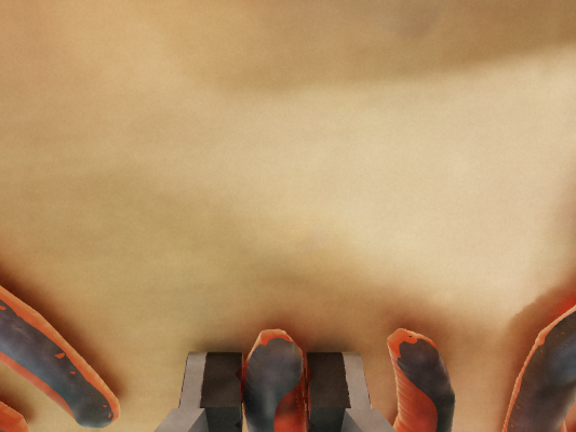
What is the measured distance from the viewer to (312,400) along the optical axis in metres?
0.11

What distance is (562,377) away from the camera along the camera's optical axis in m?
0.11

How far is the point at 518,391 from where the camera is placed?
12.3 centimetres

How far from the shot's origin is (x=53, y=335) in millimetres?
105

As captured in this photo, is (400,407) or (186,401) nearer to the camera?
(186,401)

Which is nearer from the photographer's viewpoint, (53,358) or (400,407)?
(53,358)

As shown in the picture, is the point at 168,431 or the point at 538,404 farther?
the point at 538,404

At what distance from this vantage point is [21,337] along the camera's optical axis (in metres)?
0.10

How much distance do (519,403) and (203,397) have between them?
0.09 metres

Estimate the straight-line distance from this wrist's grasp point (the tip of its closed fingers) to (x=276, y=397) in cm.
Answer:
1.8

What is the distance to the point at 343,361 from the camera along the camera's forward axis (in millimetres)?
116

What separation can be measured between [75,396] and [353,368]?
0.07m

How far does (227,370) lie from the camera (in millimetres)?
112

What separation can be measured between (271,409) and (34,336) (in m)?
0.06

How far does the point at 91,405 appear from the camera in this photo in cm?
11.6

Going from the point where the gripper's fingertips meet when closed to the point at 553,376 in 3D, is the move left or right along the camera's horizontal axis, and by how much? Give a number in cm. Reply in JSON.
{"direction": "right", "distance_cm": 6.8}

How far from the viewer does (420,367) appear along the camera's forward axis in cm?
10.1

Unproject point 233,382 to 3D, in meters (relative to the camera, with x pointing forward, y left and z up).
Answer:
(0.109, 0.014, -0.042)

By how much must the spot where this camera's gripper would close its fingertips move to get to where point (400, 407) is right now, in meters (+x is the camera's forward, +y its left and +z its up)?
(0.000, -0.035, -0.013)

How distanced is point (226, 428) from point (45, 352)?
4.8 centimetres

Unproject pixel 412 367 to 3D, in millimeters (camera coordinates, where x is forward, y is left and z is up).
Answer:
(103, -28, -35)

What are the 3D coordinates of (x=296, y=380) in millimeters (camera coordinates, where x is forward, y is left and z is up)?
(105, -2, -39)
